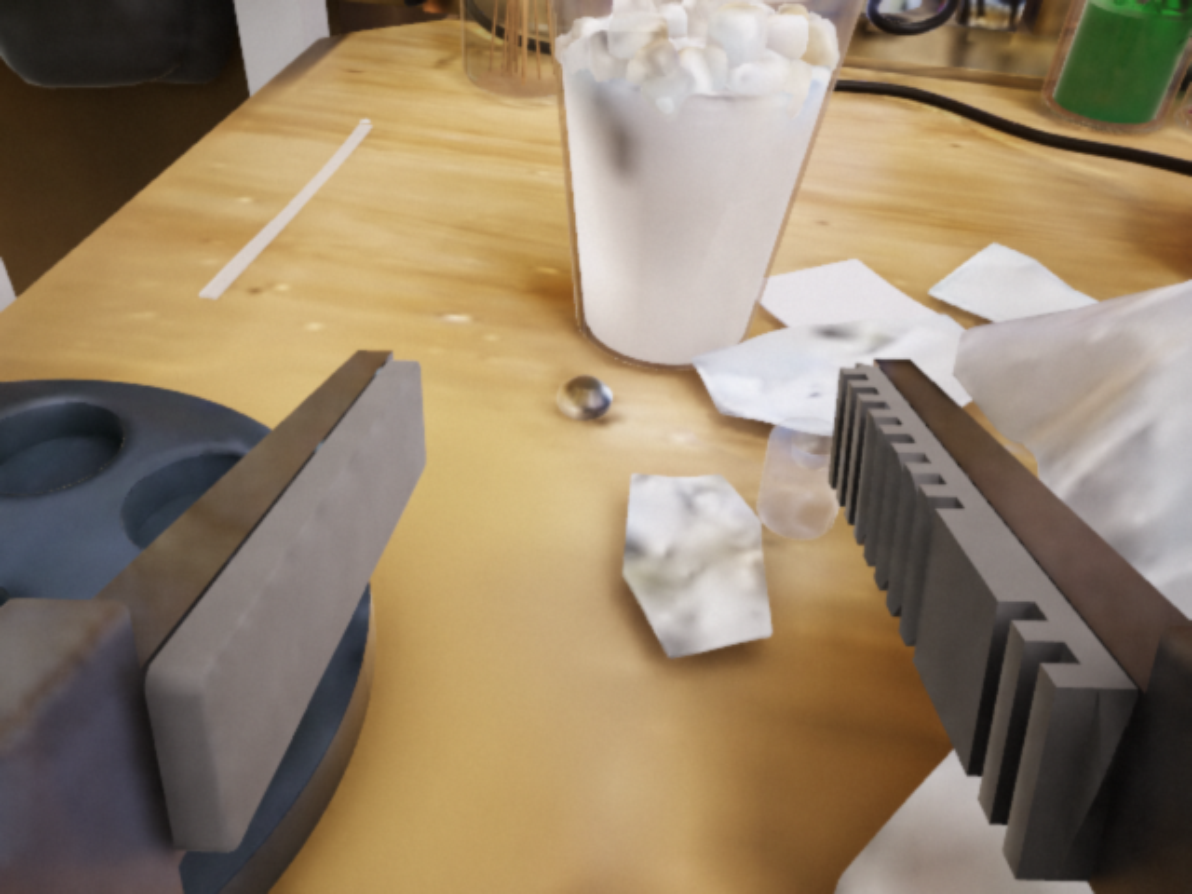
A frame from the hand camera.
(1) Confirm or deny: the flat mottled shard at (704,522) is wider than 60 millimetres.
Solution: no
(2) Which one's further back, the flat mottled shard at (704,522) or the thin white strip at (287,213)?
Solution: thin white strip
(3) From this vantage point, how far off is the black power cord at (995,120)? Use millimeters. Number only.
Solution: 496
